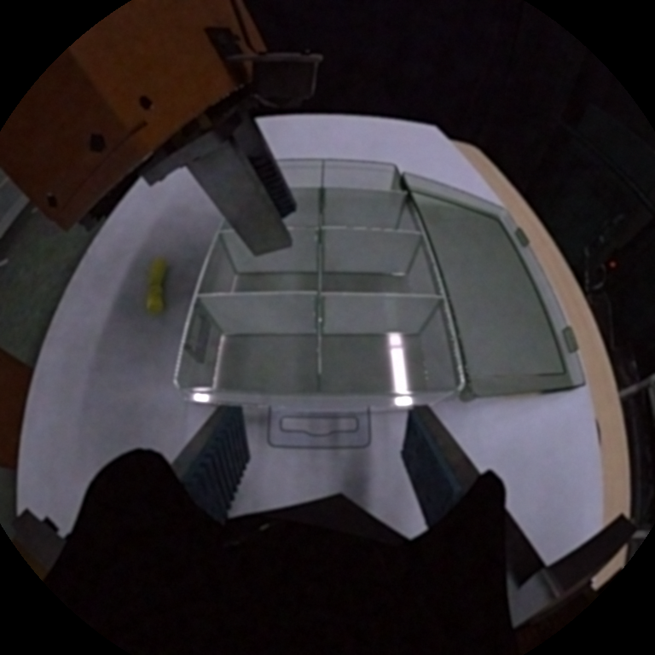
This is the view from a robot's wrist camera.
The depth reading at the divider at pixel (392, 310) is 0.136m.
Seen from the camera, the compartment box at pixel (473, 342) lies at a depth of 0.134m.
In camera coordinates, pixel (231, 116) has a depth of 0.069m.
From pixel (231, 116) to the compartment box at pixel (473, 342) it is 0.159m.
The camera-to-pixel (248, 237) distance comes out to 0.128m.
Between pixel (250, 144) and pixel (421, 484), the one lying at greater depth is pixel (250, 144).
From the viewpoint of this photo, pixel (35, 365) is 0.758m away.
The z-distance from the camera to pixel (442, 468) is 0.055m.
